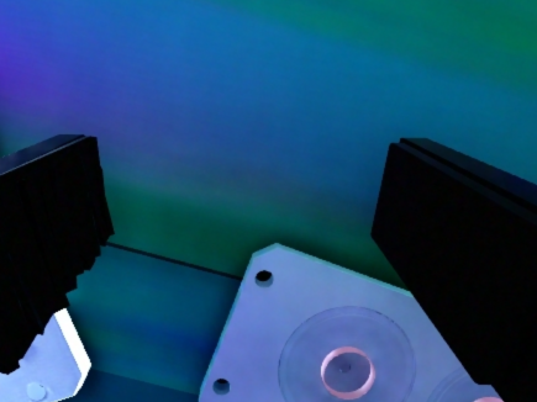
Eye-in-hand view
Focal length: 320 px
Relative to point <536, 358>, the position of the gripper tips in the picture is higher.
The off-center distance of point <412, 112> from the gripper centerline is 6.5 centimeters right.
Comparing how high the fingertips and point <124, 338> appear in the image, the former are higher.
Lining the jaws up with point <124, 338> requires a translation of 4.9 centimeters left and 7.3 centimeters down.
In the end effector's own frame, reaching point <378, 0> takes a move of 4.9 centimeters right, 5.1 centimeters up and 5.8 centimeters forward.
